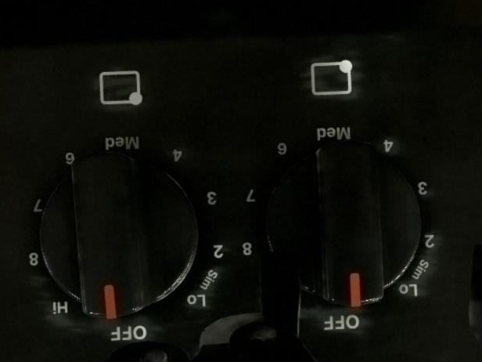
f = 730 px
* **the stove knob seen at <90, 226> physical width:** 50 mm.
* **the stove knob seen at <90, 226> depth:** 212 mm.
